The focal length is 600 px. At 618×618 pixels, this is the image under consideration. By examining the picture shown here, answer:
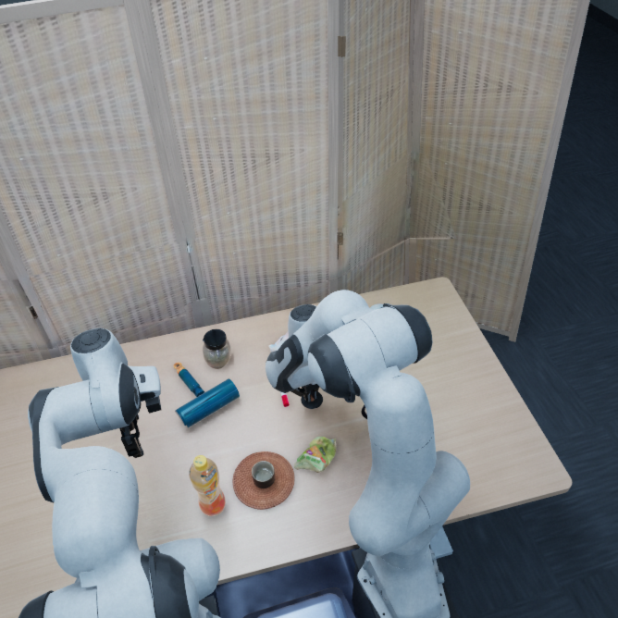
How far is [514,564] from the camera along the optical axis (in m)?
2.082

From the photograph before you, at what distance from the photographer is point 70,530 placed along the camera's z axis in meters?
0.715

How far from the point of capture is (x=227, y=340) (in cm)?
178.1

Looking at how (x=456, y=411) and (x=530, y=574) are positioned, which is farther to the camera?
(x=530, y=574)

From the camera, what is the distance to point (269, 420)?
5.501 ft

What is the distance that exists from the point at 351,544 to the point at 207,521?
1.167 feet

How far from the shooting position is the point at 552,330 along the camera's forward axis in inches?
109.70

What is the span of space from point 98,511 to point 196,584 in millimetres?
363

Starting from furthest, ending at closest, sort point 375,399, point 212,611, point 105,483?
point 212,611, point 375,399, point 105,483

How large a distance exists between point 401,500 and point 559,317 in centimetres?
207.7

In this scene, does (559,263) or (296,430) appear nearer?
(296,430)

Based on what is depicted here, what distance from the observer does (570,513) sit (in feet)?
7.218

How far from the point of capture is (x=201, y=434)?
1.651 metres

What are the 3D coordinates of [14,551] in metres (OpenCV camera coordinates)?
(-0.715, 0.590, 1.439)

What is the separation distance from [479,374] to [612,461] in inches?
37.76

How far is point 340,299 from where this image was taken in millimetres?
1075

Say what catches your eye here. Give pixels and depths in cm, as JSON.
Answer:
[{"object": "green snack bag", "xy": [318, 453], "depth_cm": 156.0}, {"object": "cup", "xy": [263, 475], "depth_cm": 154.7}, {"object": "teal cylinder", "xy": [210, 402], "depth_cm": 165.4}, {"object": "drink bottle", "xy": [207, 493], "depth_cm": 139.6}, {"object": "coaster", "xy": [259, 497], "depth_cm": 151.6}, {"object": "glass jar", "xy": [216, 359], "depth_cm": 176.6}]

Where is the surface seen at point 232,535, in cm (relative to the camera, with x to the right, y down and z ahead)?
(-18.6, 55.1, 145.8)
